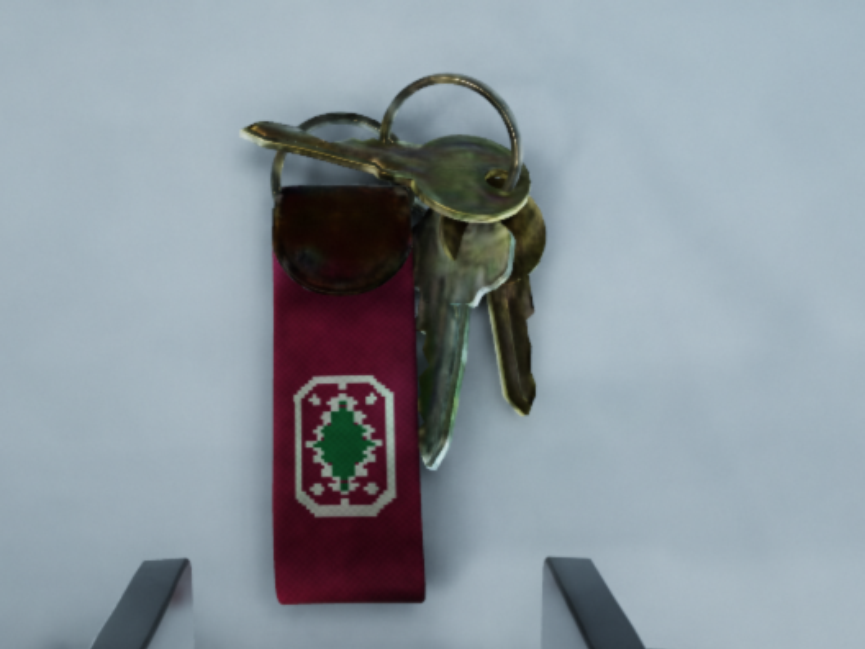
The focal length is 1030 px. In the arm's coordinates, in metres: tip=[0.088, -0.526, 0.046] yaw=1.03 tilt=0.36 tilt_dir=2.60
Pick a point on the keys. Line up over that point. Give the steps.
Keys: at (326, 513)
Where the gripper would land: (365, 600)
Offset right in the image ≈ -0.008 m
Offset up in the image ≈ 0.015 m
Image right, in the arm's axes = (cos(yaw), sin(yaw)) = (cos(1.03), sin(1.03)) = (0.515, 0.857)
Image up, in the arm's axes = (-sin(yaw), cos(yaw)) = (-0.857, 0.515)
Move = offset right · image right + offset up · image up = -0.008 · (0.515, 0.857) + 0.015 · (-0.857, 0.515) = (-0.017, 0.001) m
Target = tip + move = (0.088, -0.526) + (-0.017, 0.001) = (0.071, -0.525) m
Distance to move = √((-0.017)² + 0.001²) = 0.017 m
Already lined up (within 0.02 m)? 0.017 < 0.02, so yes
